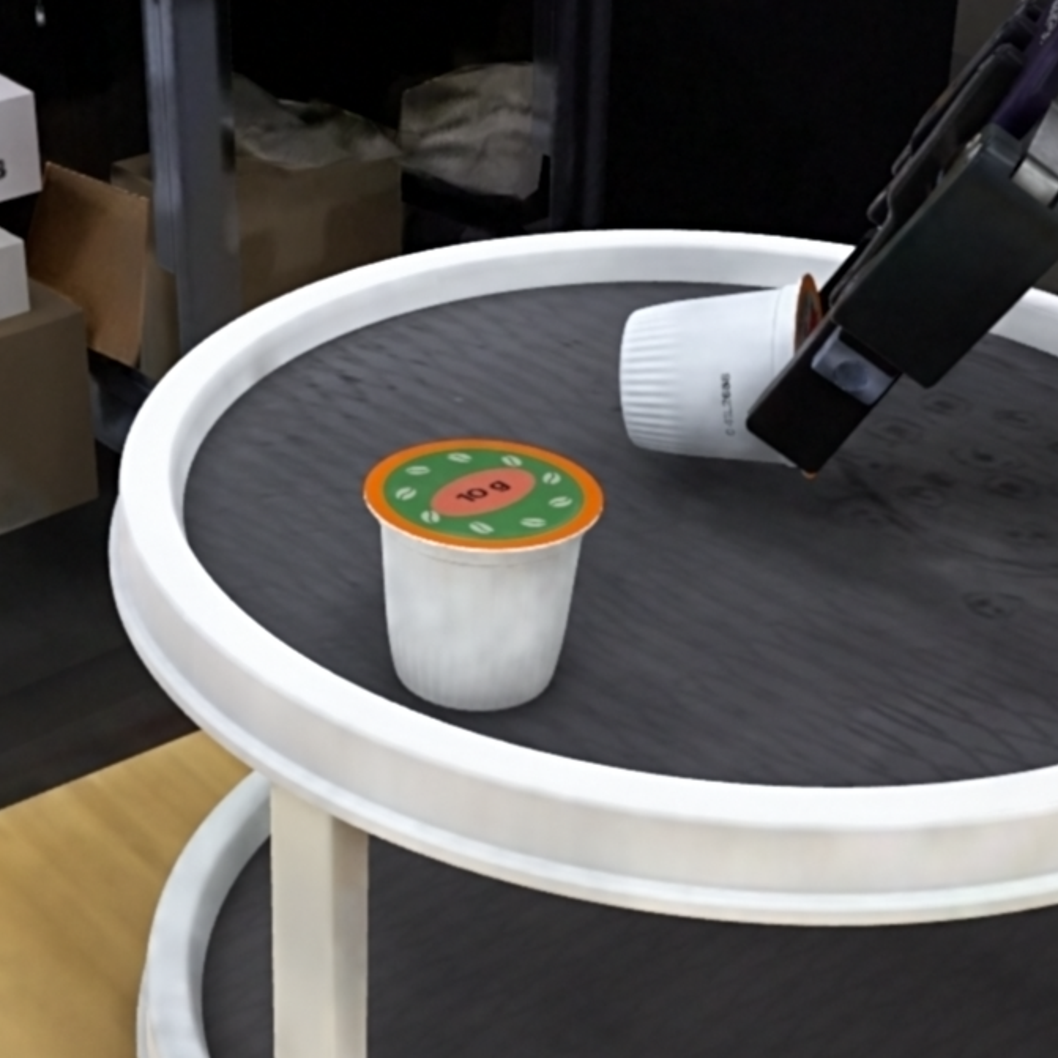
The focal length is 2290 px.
What's the depth of the upright coffee pod at <461, 532> in this frame? Answer: 465 millimeters
What width must the gripper clear to close on the upright coffee pod at <461, 532>? Answer: 40 millimeters
Check the length of the upright coffee pod at <461, 532>. Answer: 59 millimeters
